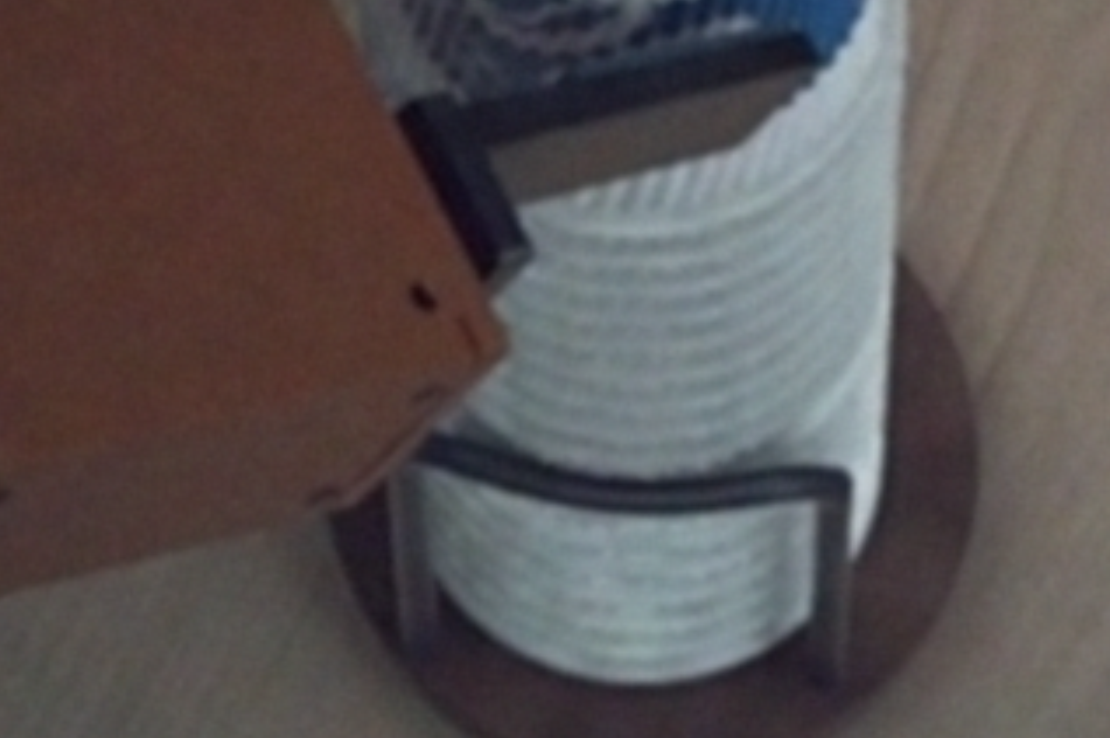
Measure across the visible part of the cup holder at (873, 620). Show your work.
Actual size ≈ 10.2 cm
Edges: (403, 679), (979, 452)
Size in pixels = sqrt((979 - 403)^2 + (679 - 452)^2) = 619 px
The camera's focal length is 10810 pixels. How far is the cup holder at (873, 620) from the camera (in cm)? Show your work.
Depth = focal length * actual size / size in pixels = 10810 * 10.2 / 619 = 178.1 cm
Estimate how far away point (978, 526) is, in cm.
178.8
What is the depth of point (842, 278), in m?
1.62
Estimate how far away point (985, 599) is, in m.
1.78
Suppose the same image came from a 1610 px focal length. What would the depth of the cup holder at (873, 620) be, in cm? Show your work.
Depth = focal length * actual size / size in pixels = 1610 * 10.2 / 619 = 26.5 cm
